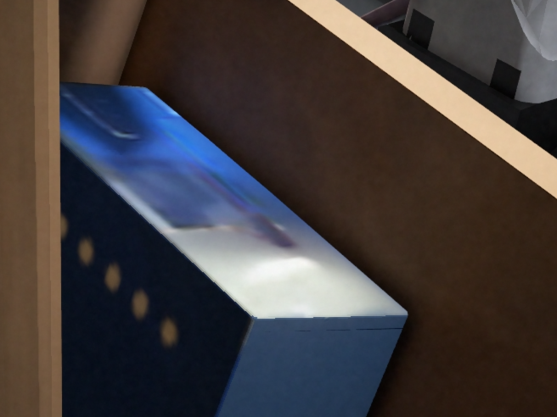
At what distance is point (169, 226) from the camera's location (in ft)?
1.511

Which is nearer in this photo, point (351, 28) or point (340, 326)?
point (340, 326)

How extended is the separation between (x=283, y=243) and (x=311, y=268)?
1.2 cm

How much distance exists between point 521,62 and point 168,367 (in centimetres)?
25.7

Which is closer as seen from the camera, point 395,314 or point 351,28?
point 395,314

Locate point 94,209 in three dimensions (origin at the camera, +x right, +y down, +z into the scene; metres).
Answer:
(-0.043, 0.000, 0.476)

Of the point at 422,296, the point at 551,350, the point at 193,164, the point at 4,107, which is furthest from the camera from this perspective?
the point at 193,164

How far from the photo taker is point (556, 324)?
434mm

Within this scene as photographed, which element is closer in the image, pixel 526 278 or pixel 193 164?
pixel 526 278

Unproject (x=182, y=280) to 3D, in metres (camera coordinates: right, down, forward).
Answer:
(-0.021, 0.016, 0.450)

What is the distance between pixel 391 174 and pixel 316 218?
0.093 feet

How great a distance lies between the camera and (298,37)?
503 millimetres

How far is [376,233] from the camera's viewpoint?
0.478 meters

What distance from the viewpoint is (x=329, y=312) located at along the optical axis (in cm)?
44.7

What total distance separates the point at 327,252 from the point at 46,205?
316 millimetres

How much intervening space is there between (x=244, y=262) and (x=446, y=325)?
0.048 meters

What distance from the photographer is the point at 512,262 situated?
44.4 cm

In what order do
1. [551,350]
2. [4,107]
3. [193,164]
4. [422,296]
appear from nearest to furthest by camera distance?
[4,107] → [551,350] → [422,296] → [193,164]

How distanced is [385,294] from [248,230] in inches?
1.40

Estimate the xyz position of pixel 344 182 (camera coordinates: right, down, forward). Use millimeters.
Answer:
(16, -6, 488)

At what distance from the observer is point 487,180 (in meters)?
0.451

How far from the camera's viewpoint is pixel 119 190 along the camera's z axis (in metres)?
0.470

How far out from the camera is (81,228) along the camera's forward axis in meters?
0.480
